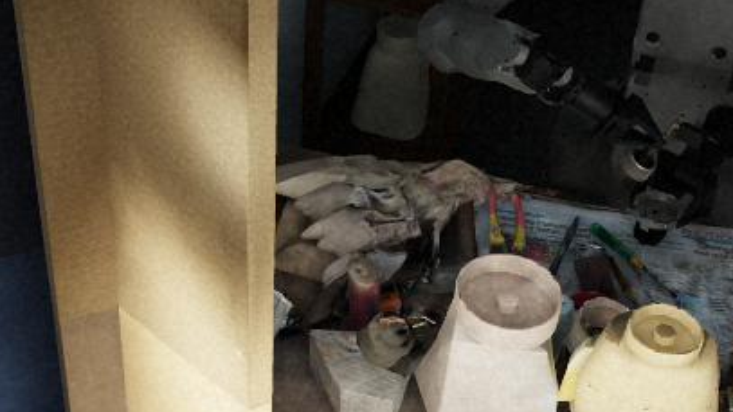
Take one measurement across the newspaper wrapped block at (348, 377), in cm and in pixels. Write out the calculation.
Physical size ≈ 13.3 cm
Edge pixels: (311, 368), (405, 392)
Size in the image = √((405 - 311)² + (392 - 368)²) = 97 px
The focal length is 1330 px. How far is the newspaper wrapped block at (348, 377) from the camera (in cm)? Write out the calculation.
Depth = focal length · physical size / size in the image = 1330 · 13.3 / 97 = 182.4 cm
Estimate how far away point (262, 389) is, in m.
1.279
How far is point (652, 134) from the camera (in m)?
1.955
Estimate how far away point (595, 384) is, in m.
1.580
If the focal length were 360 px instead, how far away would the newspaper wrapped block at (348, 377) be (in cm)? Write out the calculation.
Depth = focal length · physical size / size in the image = 360 · 13.3 / 97 = 49.4 cm
